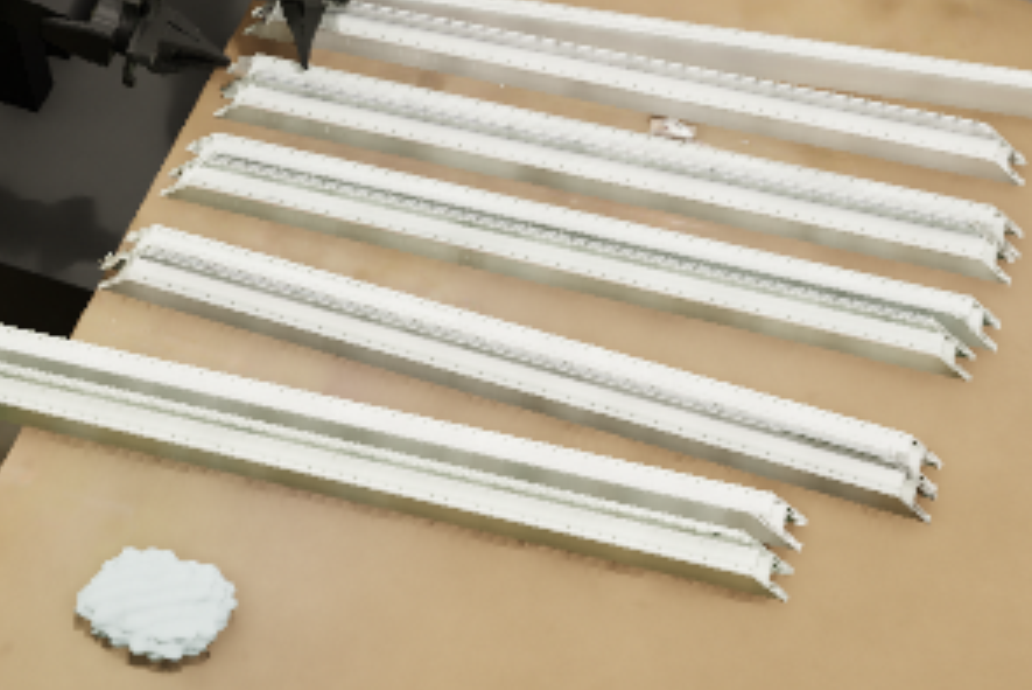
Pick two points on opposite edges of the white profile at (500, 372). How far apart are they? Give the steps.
Actual size ≈ 86.1 cm
Opposite edges: (101, 260), (937, 496)
Apparent size = √((937 − 101)² + (496 − 260)²) = 869 px
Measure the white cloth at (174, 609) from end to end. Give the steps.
Actual size ≈ 12.8 cm
Opposite edges: (95, 578), (223, 629)
Apparent size = √((223 − 95)² + (629 − 578)²) = 138 px
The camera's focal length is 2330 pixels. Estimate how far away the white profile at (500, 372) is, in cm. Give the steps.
Depth = focal length × actual size ÷ apparent size = 2330 × 86.1 ÷ 869 = 230.9 cm
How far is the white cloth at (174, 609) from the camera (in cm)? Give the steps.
Depth = focal length × actual size ÷ apparent size = 2330 × 12.8 ÷ 138 = 216.1 cm
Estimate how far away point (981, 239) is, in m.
2.373
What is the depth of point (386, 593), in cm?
218.0
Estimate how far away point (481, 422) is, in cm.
228.6
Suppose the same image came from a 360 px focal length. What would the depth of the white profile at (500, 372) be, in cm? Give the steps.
Depth = focal length × actual size ÷ apparent size = 360 × 86.1 ÷ 869 = 35.7 cm
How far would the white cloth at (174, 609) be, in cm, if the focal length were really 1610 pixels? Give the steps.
Depth = focal length × actual size ÷ apparent size = 1610 × 12.8 ÷ 138 = 149.3 cm
